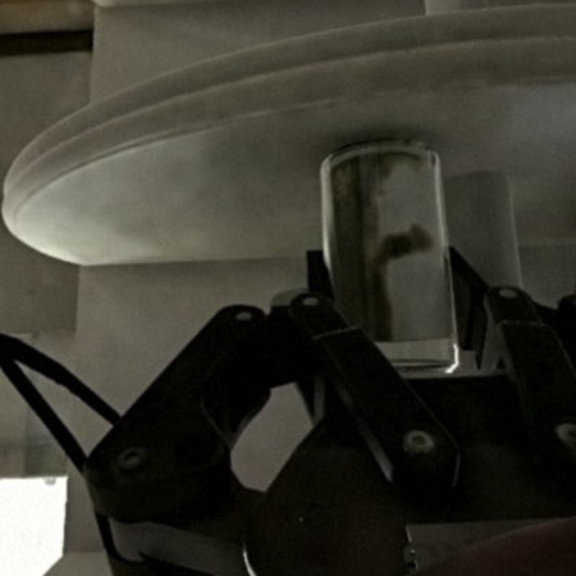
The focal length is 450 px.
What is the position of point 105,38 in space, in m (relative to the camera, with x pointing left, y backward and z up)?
(0.182, -0.437, 0.258)

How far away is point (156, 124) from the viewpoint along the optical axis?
141mm

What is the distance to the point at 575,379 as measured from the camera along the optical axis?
3.45 inches

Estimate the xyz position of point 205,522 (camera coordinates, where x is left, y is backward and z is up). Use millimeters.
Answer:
(13, -80, -37)

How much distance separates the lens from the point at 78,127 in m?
0.16

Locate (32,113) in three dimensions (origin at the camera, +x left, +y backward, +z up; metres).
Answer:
(0.530, -0.937, 0.382)

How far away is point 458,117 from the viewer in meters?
0.13

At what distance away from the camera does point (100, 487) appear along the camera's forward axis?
0.08 meters

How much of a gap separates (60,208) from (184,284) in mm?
193

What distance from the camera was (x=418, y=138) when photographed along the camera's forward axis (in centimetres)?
14.9

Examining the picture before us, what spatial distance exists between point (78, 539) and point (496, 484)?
1.380ft

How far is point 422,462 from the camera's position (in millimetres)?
73

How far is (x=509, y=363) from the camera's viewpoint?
0.312 ft

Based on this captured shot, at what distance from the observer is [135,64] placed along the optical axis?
43.2 cm
